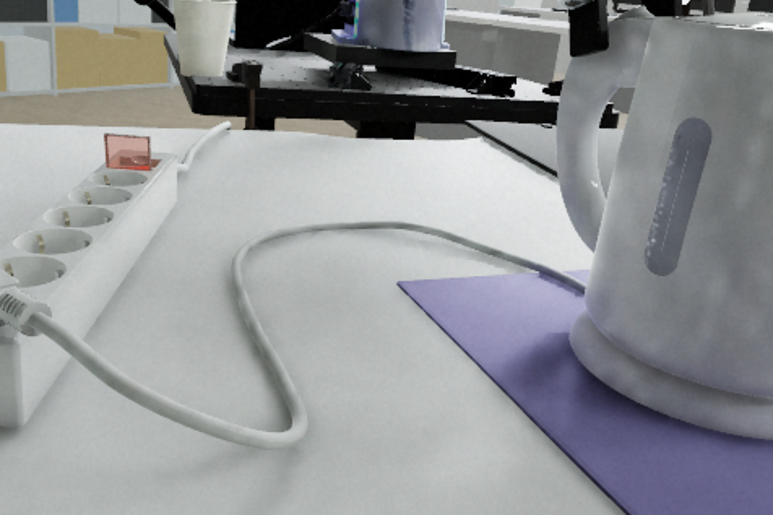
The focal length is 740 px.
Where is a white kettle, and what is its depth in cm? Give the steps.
Pixel: (692, 280)
Endpoints: (734, 392), (752, 13)
Apparent size = √((752 − 734)² + (392 − 13)²) = 379 px
True size ≈ 16.5 cm
Distance from the camera = focal length × true size ÷ apparent size = 740 × 16.5 ÷ 379 = 32.2 cm
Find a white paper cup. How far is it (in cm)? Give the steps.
Pixel: (197, 49)
Endpoints: (177, 36), (228, 36)
Apparent size = 228 − 177 = 51 px
True size ≈ 7.2 cm
Distance from the camera = focal length × true size ÷ apparent size = 740 × 7.2 ÷ 51 = 104.5 cm
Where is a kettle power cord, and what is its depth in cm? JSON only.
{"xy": [254, 325], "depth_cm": 39.6}
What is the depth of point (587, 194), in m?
0.44
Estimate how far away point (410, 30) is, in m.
1.11
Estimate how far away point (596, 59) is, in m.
0.42
